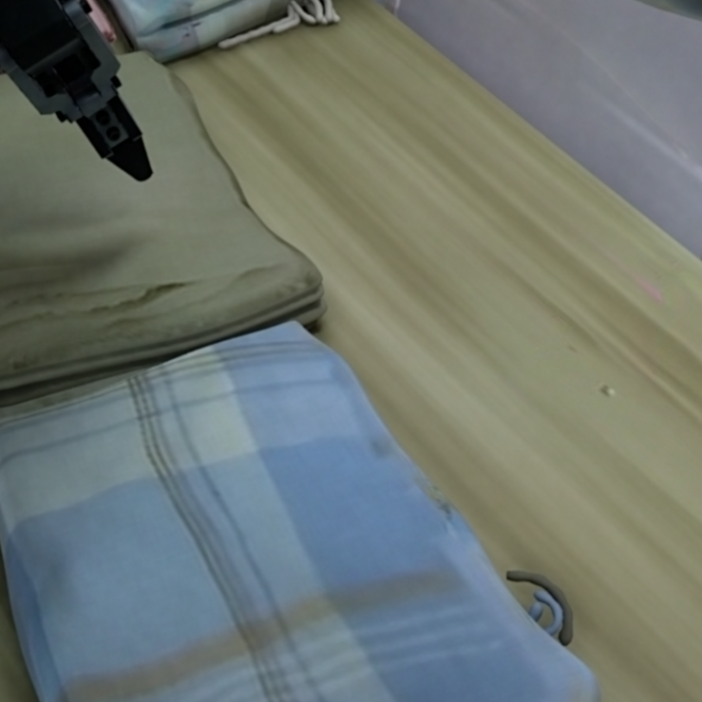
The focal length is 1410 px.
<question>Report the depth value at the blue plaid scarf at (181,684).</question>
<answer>approx. 492 millimeters</answer>
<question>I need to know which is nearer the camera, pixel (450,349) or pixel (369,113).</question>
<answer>pixel (450,349)</answer>
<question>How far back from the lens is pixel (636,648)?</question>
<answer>approx. 592 millimeters</answer>
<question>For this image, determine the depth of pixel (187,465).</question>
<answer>approx. 562 millimeters</answer>
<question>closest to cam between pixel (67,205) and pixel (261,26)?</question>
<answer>pixel (67,205)</answer>
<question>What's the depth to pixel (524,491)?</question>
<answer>approx. 644 millimeters</answer>
